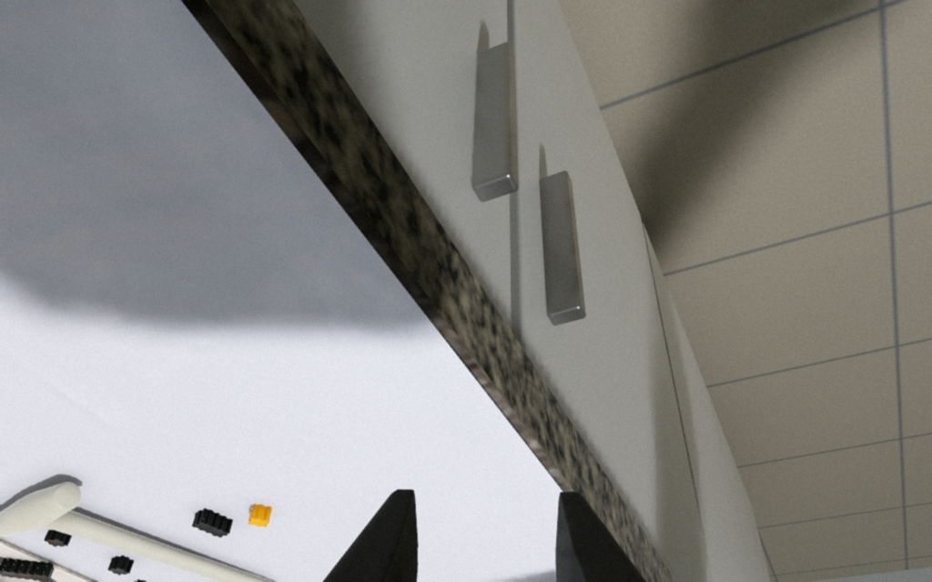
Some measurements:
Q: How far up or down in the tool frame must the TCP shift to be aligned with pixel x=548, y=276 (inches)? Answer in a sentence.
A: The TCP, moving up or down in the gripper frame to center on pixel x=548, y=276, needs to go 4.1 in down.
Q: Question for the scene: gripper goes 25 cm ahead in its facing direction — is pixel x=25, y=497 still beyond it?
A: No
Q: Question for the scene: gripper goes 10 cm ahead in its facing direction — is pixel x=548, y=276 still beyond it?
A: Yes
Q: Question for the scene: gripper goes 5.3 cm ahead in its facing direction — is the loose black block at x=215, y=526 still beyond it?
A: Yes
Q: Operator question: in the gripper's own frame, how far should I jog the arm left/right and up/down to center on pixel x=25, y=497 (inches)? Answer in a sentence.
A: The sideways and vertical offset from the gripper's axis to pixel x=25, y=497 is 6.5 in to the left and 4.1 in down.
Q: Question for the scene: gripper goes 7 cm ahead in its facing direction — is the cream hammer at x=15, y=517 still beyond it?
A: Yes
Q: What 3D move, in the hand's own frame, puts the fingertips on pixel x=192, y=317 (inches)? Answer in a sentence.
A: Using the gripper's own axes, the move from the fingertips to pixel x=192, y=317 is 3.0 in to the left, 0.4 in down and 3.1 in forward.
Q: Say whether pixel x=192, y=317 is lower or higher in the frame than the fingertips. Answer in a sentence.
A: In the frame, pixel x=192, y=317 appears higher than the fingertips.
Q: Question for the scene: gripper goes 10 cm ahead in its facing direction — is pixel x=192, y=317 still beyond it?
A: No
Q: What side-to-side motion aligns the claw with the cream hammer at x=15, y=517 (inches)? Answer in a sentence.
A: The lateral move that lines the hand up with the cream hammer at x=15, y=517 is 6.6 in to the left.
